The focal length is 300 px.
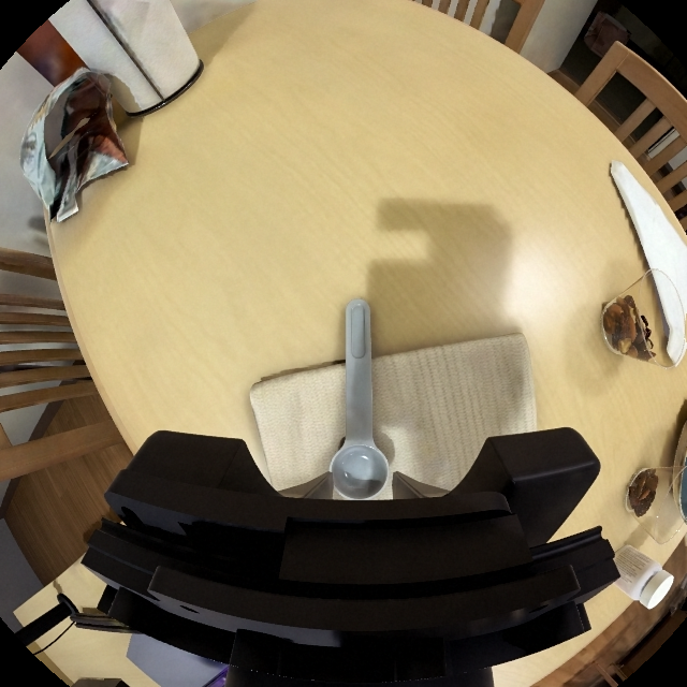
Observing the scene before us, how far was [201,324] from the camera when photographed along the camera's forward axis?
0.245 m

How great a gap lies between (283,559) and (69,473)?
6.147 ft

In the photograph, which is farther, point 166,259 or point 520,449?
point 166,259

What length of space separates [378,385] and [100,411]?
1.421 m

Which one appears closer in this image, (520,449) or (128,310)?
(520,449)

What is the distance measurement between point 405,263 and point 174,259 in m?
0.215

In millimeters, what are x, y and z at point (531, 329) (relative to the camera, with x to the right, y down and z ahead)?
(164, -13, 229)

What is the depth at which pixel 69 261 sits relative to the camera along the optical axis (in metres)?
0.266

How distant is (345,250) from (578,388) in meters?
0.249

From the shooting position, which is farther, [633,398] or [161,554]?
[633,398]

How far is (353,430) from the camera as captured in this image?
0.204 m

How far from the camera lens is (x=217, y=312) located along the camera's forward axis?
245 mm

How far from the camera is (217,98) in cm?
27.5

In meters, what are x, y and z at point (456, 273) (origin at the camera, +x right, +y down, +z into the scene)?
(0.095, -0.059, 0.237)

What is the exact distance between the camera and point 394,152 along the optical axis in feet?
0.824

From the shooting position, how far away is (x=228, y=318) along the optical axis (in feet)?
0.801

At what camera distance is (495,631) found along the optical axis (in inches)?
0.96
